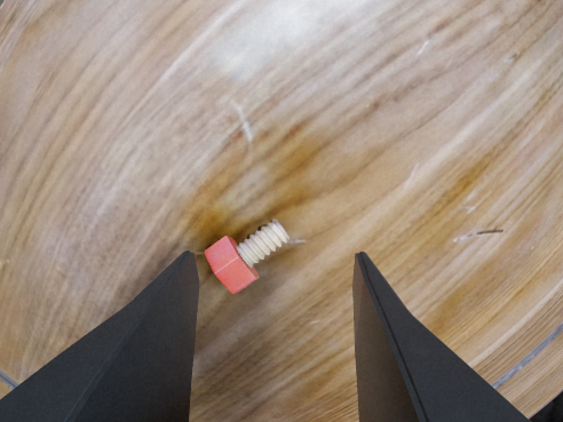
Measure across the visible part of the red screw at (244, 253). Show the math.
Real size ≈ 3.3 cm
Opposite edges: (215, 275), (282, 227)
Apparent size = √((282 - 215)² + (275 - 227)²) = 82 px
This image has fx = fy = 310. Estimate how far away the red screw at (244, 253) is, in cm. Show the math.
Distance from the camera = focal length × real size / apparent size = 310 × 3.3 / 82 = 12.5 cm
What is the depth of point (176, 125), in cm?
11.2
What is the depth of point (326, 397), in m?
0.202
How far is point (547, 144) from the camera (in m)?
0.137
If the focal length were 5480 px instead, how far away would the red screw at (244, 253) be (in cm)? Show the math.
Distance from the camera = focal length × real size / apparent size = 5480 × 3.3 / 82 = 220.5 cm
